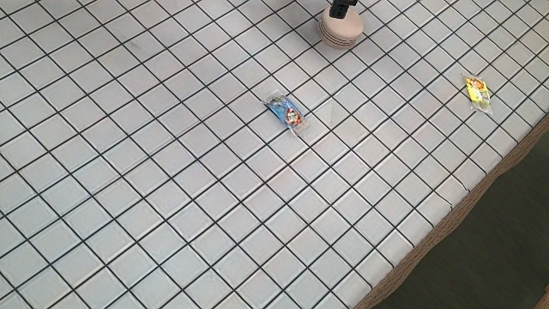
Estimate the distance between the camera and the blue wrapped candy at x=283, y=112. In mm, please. 1196 mm
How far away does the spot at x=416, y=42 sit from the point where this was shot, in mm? 1376 mm
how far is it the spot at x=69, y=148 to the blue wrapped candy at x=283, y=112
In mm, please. 292 mm
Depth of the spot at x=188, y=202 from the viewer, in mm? 1076 mm
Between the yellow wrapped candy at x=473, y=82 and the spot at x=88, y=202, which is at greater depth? the yellow wrapped candy at x=473, y=82
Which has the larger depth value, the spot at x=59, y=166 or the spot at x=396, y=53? the spot at x=396, y=53
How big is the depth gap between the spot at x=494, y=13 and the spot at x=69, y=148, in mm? 417 mm
